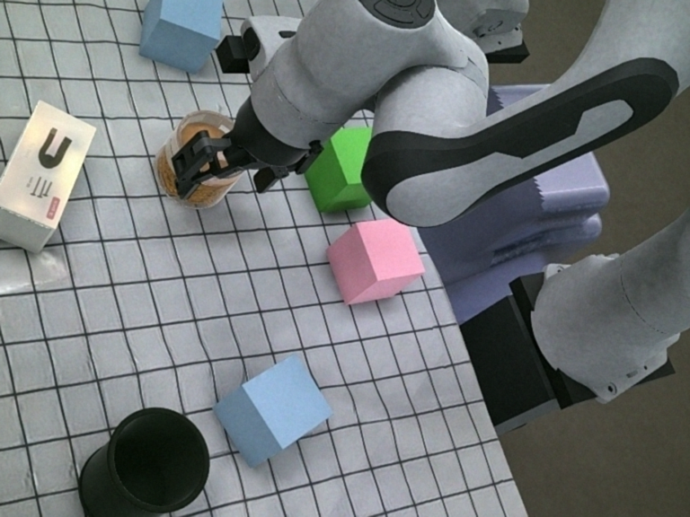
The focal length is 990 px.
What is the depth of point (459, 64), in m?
0.821
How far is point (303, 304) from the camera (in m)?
1.079
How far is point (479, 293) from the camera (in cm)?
153.9
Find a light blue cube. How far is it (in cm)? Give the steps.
Position in the image: (249, 416)
Endpoints: (230, 437), (315, 383)
Apparent size = √((315 - 230)² + (437 - 383)²) = 101 px
Physical size ≈ 9.8 cm
Depth = focal length · physical size / apparent size = 990 · 9.8 / 101 = 96.1 cm
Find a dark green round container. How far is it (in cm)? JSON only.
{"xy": [158, 480], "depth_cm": 90.9}
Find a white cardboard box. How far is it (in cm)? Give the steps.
Position in the image: (39, 210)
Endpoints: (11, 243), (65, 113)
Apparent size = √((65 - 11)² + (243 - 113)²) = 141 px
Physical size ≈ 13.6 cm
Depth = focal length · physical size / apparent size = 990 · 13.6 / 141 = 95.5 cm
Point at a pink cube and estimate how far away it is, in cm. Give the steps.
Position in the image: (358, 266)
Endpoints: (334, 274), (414, 244)
Apparent size = √((414 - 334)² + (274 - 244)²) = 85 px
Physical size ≈ 9.6 cm
Depth = focal length · physical size / apparent size = 990 · 9.6 / 85 = 111.8 cm
